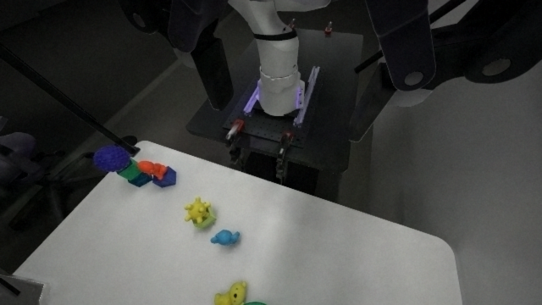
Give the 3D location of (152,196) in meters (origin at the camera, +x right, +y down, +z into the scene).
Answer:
(-0.434, 0.163, 0.603)

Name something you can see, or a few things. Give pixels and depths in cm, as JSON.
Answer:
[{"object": "chair", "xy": [20, 145], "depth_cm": 99.7}, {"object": "blue toy", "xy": [225, 236], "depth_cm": 44.7}, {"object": "purple ball", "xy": [112, 155], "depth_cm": 49.3}, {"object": "yellow spiky toy", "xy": [194, 211], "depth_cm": 46.2}, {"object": "green block", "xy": [130, 168], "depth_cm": 55.8}]

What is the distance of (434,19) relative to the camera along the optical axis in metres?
0.51

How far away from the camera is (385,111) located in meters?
1.31

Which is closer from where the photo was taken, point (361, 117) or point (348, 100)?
point (361, 117)

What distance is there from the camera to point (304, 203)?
56.5 centimetres

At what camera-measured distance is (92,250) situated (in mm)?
520

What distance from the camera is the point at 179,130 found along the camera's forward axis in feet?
5.18

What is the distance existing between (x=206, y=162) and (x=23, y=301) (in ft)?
1.94

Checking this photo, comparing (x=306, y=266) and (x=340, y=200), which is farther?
(x=340, y=200)

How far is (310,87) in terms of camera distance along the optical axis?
0.67m

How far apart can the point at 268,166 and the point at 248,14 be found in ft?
2.75

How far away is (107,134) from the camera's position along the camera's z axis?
0.59m

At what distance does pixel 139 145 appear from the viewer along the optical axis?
0.73m

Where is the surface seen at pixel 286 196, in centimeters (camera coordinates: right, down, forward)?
(5.5, 15.7, 58.1)

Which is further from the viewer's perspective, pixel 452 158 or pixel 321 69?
pixel 321 69

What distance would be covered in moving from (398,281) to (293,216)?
0.32 meters

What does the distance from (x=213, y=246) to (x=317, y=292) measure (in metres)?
0.32
